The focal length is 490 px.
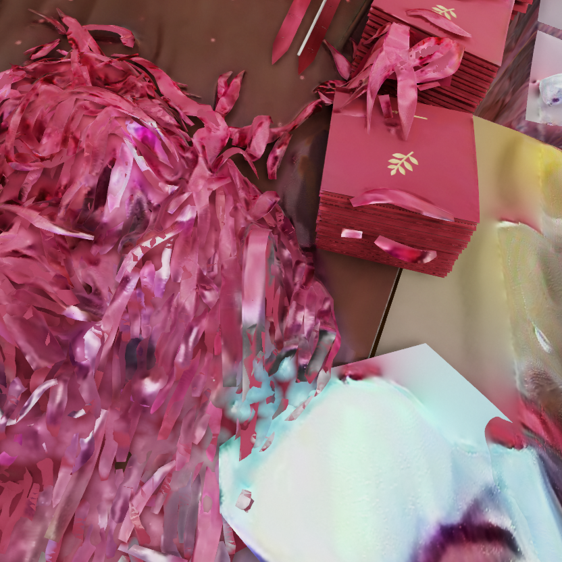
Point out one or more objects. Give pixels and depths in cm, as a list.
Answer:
- white sheet (417, 537): 43.7 cm

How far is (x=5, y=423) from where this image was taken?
38.5 cm

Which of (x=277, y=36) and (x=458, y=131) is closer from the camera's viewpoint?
(x=458, y=131)

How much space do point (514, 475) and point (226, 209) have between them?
38.9cm

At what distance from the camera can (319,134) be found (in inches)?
21.65

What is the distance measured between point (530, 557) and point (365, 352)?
0.837 feet

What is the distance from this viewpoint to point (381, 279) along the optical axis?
0.514 meters

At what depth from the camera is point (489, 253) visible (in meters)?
0.553

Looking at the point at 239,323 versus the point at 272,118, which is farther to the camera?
the point at 272,118

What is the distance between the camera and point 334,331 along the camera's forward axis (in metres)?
0.460

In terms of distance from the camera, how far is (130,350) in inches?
17.94

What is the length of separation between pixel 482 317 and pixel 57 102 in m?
0.491

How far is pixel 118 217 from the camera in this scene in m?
0.480

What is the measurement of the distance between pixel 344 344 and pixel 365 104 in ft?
0.781

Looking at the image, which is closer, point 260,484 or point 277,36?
point 260,484

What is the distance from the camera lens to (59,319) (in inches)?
17.73

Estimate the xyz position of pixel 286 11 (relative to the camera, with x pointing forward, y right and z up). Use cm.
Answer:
(58.8, 0.7, 31.7)

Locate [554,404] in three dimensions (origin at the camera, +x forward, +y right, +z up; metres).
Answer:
(0.522, 0.298, -0.134)
